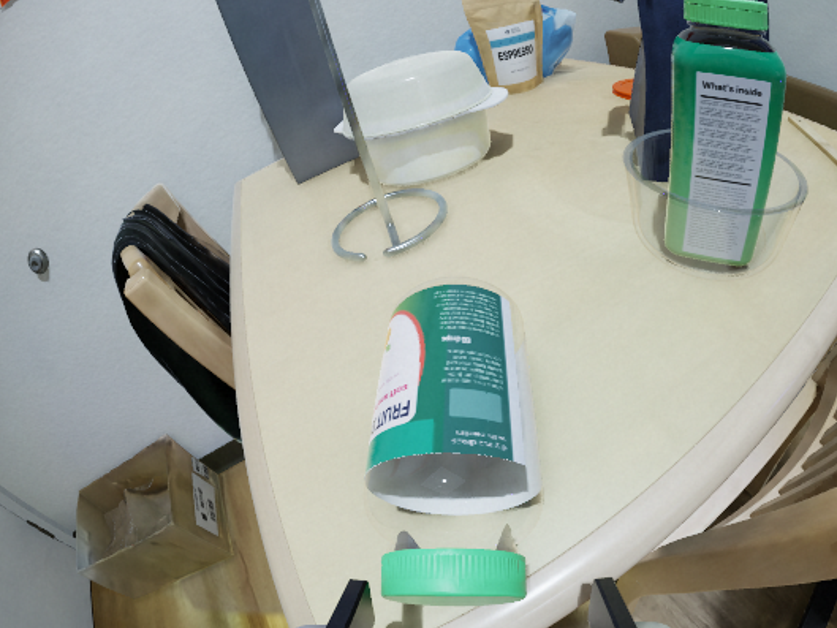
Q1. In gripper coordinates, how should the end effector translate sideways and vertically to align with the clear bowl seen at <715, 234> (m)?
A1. Aligning the claw with the clear bowl seen at <715, 234> in the gripper frame takes 0.155 metres to the right and 0.156 metres up.

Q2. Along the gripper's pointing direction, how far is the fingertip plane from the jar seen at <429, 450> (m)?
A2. Ignoring sideways offset, the jar seen at <429, 450> is ahead of the fingertips along the approach axis by 0.014 metres.

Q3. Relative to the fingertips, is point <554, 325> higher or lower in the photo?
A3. Point <554, 325> is higher in the photo.

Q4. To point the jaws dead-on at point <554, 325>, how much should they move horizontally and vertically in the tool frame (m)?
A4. In gripper coordinates, pointing the fingers straight at point <554, 325> calls for a shift of 0.052 metres to the right and 0.097 metres up.

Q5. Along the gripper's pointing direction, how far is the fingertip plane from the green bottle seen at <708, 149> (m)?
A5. Ignoring sideways offset, the green bottle seen at <708, 149> is ahead of the fingertips along the approach axis by 0.090 metres.

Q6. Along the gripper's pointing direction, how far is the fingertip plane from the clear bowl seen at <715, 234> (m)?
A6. Ignoring sideways offset, the clear bowl seen at <715, 234> is ahead of the fingertips along the approach axis by 0.102 metres.

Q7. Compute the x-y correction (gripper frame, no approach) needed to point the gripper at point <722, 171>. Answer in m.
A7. The alignment correction needed for point <722, 171> in the gripper's frame is 0.161 metres to the right and 0.198 metres up.

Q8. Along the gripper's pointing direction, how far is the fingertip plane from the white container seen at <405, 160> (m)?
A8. Ignoring sideways offset, the white container seen at <405, 160> is ahead of the fingertips along the approach axis by 0.327 metres.

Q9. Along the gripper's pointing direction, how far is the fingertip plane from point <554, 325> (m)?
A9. Ignoring sideways offset, point <554, 325> is ahead of the fingertips along the approach axis by 0.153 metres.

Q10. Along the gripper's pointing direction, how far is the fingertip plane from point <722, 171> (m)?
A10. Ignoring sideways offset, point <722, 171> is ahead of the fingertips along the approach axis by 0.095 metres.

